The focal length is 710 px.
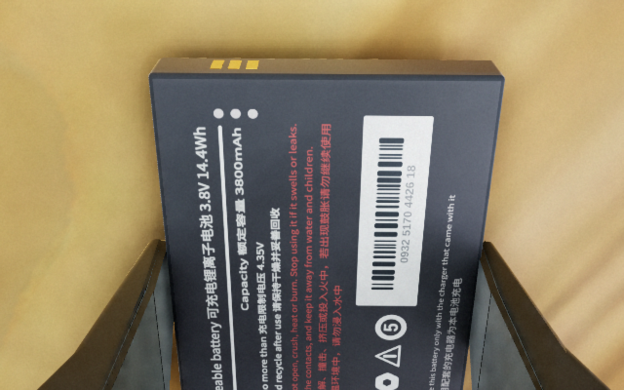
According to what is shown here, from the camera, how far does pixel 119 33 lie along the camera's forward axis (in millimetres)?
110

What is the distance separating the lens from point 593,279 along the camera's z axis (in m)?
0.133

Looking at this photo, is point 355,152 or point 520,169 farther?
point 520,169

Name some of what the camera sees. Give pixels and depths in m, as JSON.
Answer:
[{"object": "black battery", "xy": [304, 248], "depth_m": 0.110}]

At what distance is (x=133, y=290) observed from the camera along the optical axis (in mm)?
103

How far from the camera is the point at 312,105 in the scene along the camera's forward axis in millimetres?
99

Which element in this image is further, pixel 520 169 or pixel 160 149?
pixel 520 169

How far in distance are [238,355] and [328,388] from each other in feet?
0.055

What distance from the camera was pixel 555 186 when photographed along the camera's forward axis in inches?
4.90

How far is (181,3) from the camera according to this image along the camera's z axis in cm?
10.8

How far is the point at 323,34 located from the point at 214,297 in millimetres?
45

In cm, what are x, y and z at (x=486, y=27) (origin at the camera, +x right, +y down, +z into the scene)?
(2.7, -2.6, 11.2)

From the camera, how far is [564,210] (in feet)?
0.415

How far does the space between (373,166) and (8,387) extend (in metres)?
0.088

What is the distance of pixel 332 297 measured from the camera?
11.4 cm

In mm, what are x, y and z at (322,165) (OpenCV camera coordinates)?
(1, -4, 104)

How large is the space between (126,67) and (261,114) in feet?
0.088
